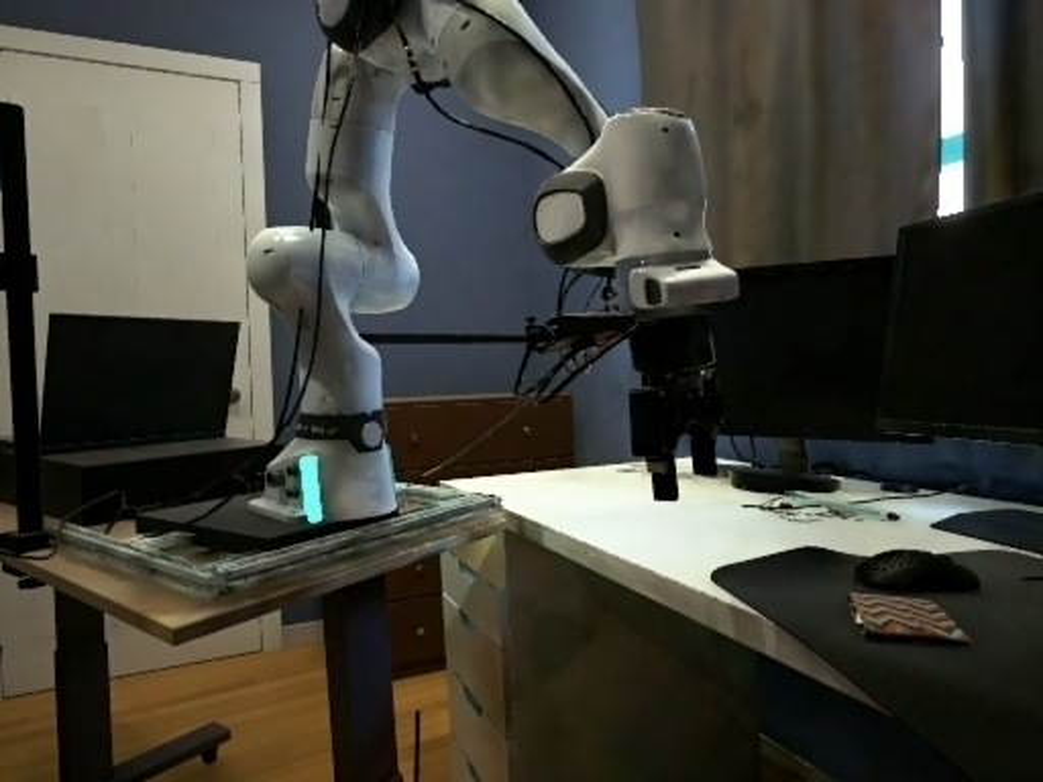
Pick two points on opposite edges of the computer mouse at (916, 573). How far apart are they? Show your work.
Physical size ≈ 4.6 cm
Endpoints: (916, 549), (916, 592)
Size in the image = 592 − 549 = 43 px
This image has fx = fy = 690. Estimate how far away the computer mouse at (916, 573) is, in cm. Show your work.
Depth = focal length × physical size / size in the image = 690 × 4.6 / 43 = 73.8 cm
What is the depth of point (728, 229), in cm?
169.2
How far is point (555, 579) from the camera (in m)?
1.277
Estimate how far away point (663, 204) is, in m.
0.587
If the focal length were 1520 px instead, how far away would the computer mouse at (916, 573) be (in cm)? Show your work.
Depth = focal length × physical size / size in the image = 1520 × 4.6 / 43 = 162.6 cm
